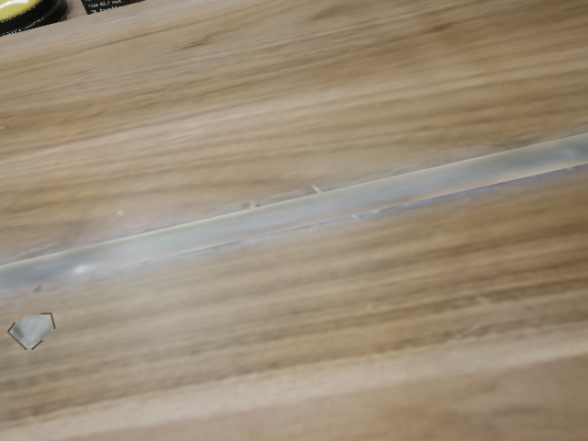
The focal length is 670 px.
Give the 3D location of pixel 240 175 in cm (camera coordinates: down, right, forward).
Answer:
(-2.0, -2.4, 30.0)

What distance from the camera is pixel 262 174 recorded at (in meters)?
0.30

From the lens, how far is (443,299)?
22.3 cm

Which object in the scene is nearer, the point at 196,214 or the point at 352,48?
the point at 196,214

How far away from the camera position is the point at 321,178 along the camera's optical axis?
0.933 feet

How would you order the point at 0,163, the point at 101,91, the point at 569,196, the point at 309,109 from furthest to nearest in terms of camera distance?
the point at 101,91
the point at 0,163
the point at 309,109
the point at 569,196

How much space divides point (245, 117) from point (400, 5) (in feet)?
0.40

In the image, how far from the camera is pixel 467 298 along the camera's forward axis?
0.725 ft

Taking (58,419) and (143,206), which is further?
(143,206)

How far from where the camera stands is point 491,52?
12.79 inches

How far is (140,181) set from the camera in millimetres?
314

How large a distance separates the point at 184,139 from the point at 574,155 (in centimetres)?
18.0

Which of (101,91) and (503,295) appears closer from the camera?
(503,295)

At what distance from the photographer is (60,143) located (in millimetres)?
357

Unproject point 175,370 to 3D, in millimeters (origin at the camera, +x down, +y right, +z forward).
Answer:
(51, -40, 227)

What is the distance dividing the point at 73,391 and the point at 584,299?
0.564 feet

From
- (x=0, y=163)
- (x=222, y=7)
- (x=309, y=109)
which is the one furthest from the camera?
(x=222, y=7)

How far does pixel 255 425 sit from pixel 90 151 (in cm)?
19.5

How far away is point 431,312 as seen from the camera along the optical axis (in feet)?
0.72

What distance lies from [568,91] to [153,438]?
0.22 meters

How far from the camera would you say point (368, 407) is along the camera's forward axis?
0.20 meters

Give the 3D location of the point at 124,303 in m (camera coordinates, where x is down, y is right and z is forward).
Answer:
(0.032, -0.065, 0.257)

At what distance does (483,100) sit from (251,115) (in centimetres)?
11.2
